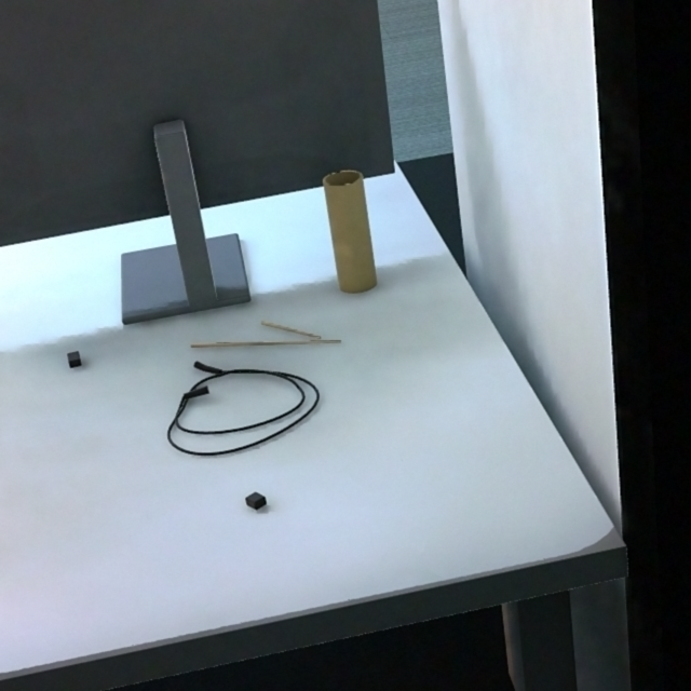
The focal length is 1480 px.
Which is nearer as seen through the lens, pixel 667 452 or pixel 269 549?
pixel 667 452

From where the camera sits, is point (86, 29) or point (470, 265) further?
point (470, 265)

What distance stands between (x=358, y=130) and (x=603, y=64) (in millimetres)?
683

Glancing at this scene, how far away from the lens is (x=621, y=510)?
1.303 meters

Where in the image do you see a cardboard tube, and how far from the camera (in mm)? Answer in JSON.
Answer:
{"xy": [338, 185], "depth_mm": 1666}

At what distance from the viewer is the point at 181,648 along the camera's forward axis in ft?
3.936

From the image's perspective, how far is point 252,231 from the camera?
76.18 inches

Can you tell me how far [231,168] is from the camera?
172.5 cm

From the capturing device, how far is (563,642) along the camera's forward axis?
1370 millimetres

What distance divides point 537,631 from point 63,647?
43.2 centimetres

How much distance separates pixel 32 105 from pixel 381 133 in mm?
409

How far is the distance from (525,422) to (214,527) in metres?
0.317

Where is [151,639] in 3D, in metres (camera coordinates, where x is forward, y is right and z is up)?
(1.205, -0.157, -0.239)

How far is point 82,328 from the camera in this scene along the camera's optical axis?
5.717ft

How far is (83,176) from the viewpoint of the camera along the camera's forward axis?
5.519ft

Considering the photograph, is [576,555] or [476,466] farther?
[476,466]

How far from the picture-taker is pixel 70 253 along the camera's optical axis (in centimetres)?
195.3

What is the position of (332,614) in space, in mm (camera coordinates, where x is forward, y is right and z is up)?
(1210, -11, -220)
